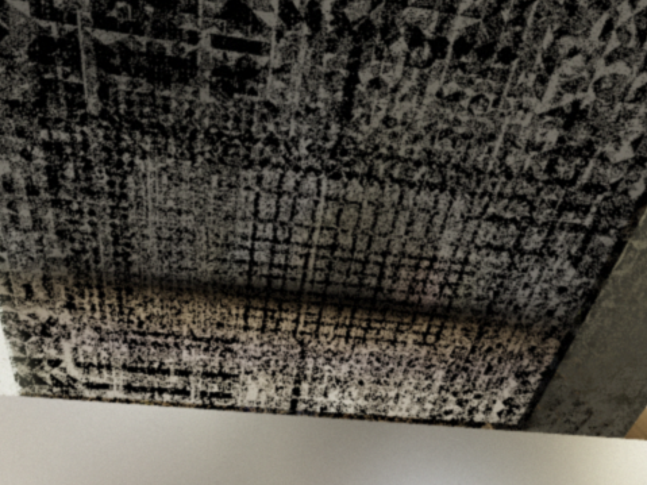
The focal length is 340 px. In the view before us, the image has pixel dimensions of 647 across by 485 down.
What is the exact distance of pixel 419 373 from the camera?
168.1cm

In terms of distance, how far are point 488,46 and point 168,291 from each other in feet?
4.806

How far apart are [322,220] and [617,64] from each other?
3.778 ft

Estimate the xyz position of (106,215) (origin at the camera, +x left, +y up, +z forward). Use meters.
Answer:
(0.830, 0.103, 1.256)

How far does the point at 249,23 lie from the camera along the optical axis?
101.8 cm

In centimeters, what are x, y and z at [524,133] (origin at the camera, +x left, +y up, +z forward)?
(-71.1, 38.9, 123.4)

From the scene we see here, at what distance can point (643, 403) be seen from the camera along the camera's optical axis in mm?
1884

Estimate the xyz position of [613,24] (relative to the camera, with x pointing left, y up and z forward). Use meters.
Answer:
(-0.954, 0.718, 1.148)

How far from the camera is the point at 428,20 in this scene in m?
1.090

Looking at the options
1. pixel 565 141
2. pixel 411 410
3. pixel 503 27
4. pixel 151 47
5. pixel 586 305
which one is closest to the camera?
pixel 151 47

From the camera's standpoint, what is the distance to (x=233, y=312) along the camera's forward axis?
1.489m

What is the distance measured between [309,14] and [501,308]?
1439 millimetres

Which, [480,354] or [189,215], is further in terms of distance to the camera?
[480,354]

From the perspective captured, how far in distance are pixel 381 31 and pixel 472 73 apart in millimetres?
352

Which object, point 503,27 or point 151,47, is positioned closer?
point 151,47

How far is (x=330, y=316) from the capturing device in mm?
1543

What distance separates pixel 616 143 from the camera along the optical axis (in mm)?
1279

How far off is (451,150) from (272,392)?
1.377 m

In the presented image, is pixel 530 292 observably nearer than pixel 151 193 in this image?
No

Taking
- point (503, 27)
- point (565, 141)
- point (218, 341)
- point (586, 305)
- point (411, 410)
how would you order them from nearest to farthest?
point (503, 27) → point (565, 141) → point (218, 341) → point (586, 305) → point (411, 410)

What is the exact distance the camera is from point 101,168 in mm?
1183

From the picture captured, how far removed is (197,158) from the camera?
3.850 feet

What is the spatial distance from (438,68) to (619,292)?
128.3 cm
